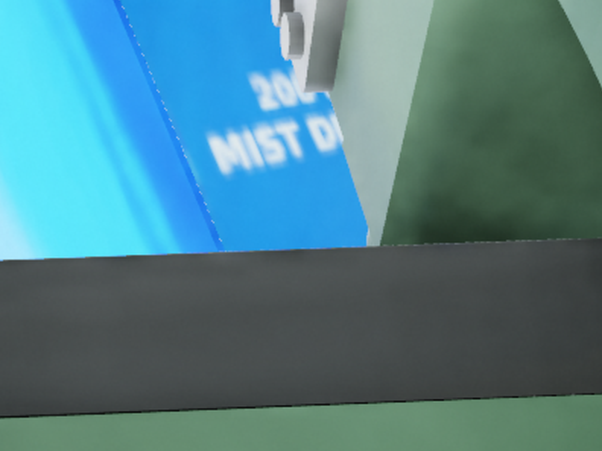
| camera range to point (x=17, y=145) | 5.0 in. |
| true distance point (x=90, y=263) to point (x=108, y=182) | 3.7 in. |
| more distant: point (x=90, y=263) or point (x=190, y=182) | Point (x=190, y=182). |
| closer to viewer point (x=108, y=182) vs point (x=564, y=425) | Point (x=564, y=425). |
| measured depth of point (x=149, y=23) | 4.6 in. |
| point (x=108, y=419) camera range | 0.9 in. |
